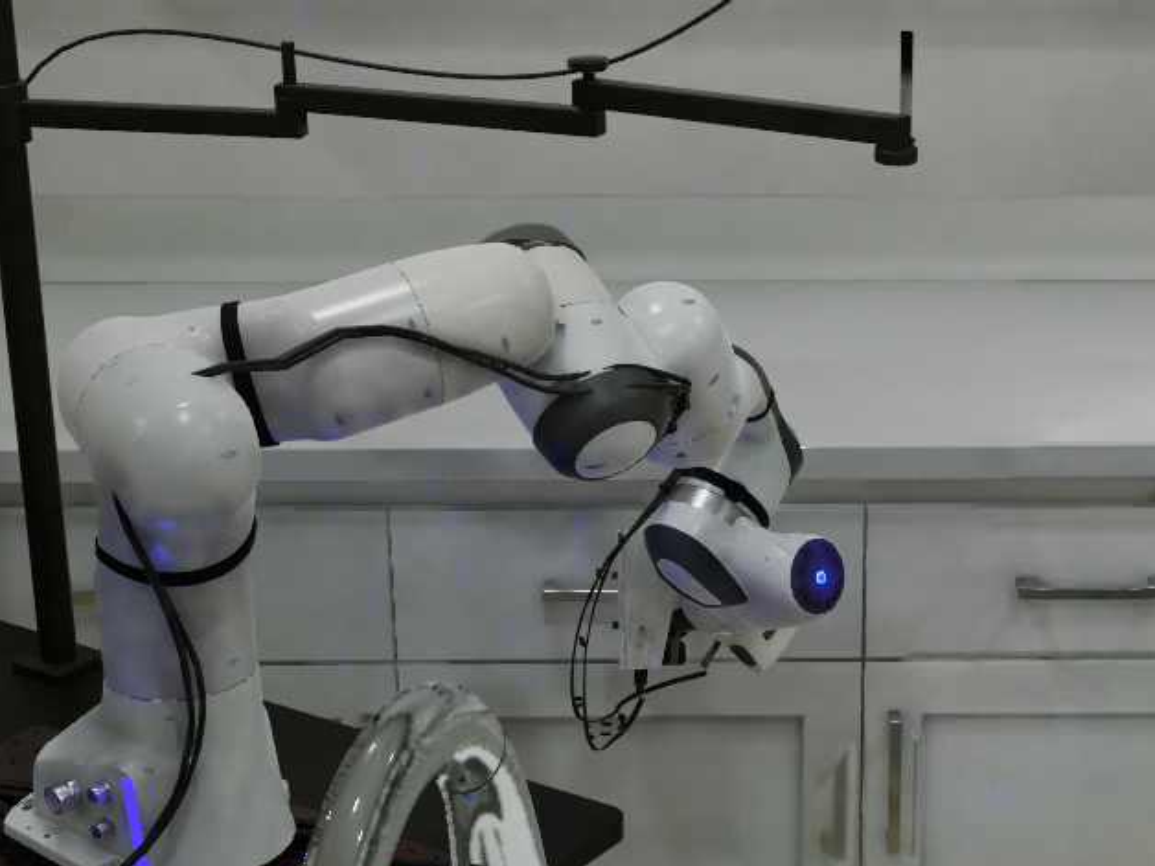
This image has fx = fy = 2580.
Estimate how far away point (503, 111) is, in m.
2.061
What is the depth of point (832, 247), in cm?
315.4
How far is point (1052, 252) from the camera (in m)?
3.165
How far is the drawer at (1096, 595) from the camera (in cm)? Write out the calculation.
Actual span ≈ 16.7 cm
Edge pixels: (1096, 502), (1097, 656)
Span in the image = √((1097 - 1096)² + (656 - 502)²) = 154 px
Depth = focal length · actual span / span in the image = 2580 · 16.7 / 154 = 279.8 cm
